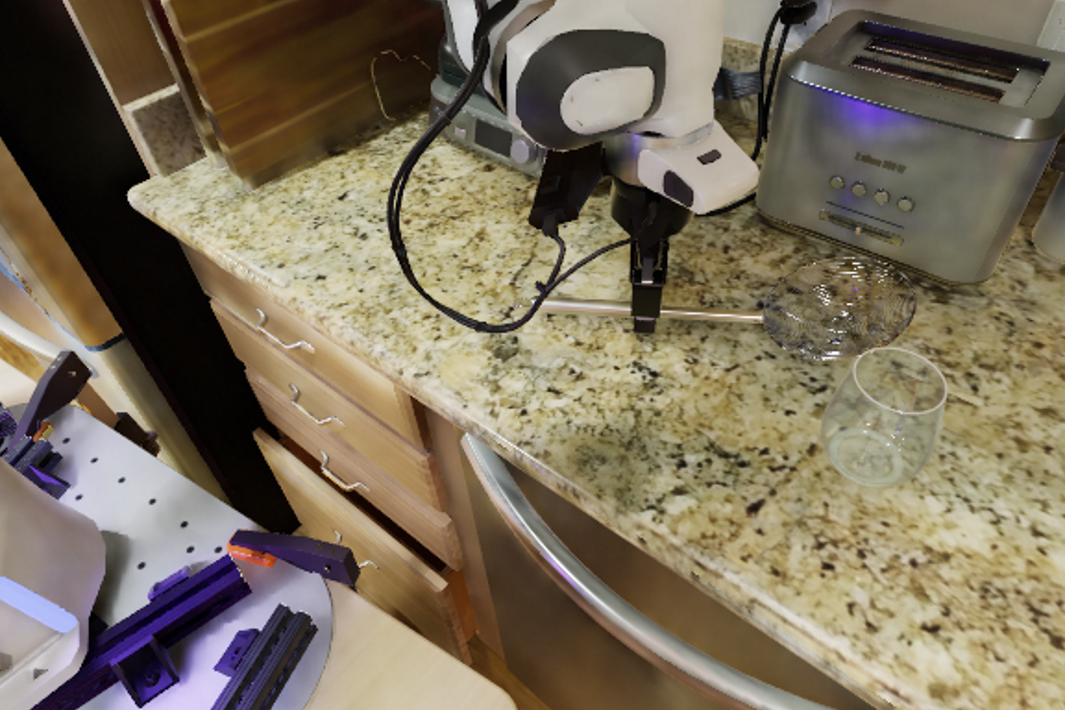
Q: Give me the direct distance from the drinking glass @ (x=877, y=440) to the metal utensil @ (x=701, y=315).
A: 228 mm
Q: Please tell me how long the drinking glass @ (x=877, y=440) is.
A: 111 mm
Q: What's the camera's distance to the drinking glass @ (x=877, y=440)?
A: 533 mm
